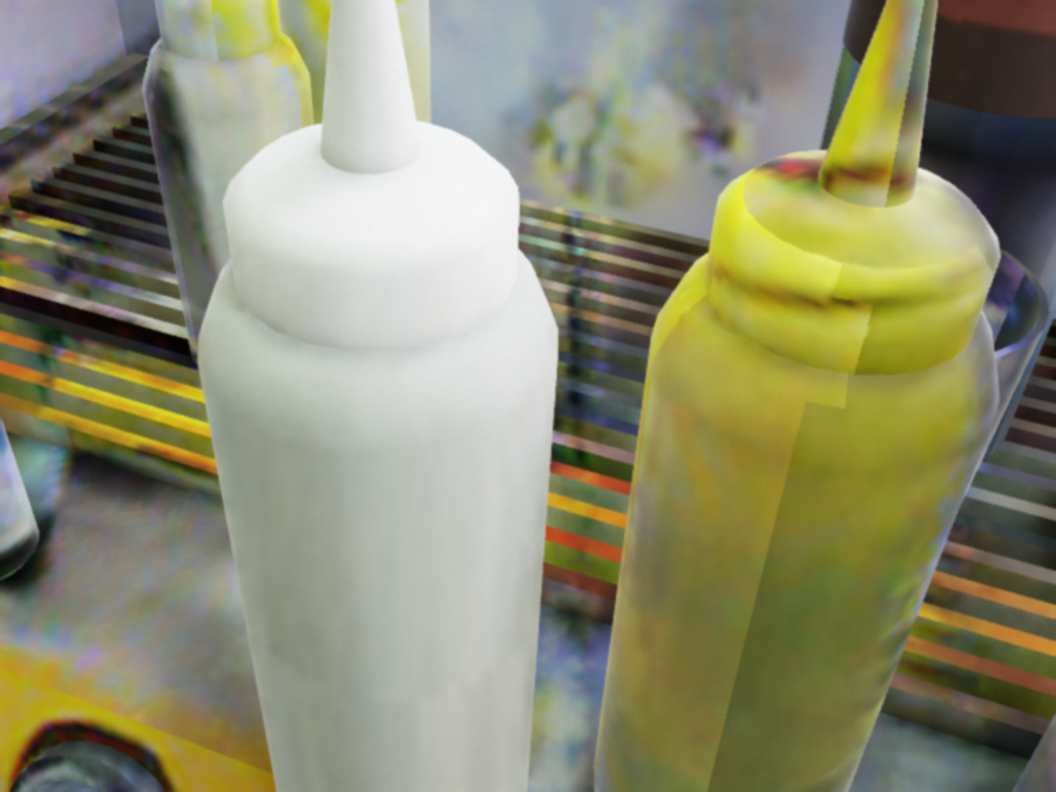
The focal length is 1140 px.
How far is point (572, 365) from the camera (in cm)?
43.2
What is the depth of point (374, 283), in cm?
16.8
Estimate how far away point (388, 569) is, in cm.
19.6
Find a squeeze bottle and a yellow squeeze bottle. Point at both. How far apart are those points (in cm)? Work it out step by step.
Squeeze bottle: at (377, 417), depth ≈ 17.7 cm
Yellow squeeze bottle: at (767, 600), depth ≈ 21.0 cm
Gap across the image ≈ 7.6 cm
Depth gap = 21.0 − 17.7 = 3.3 cm
Straight-line distance = √(gap across the image² + depth gap²) = √(7.6² + 3.3²) = 8.3 cm
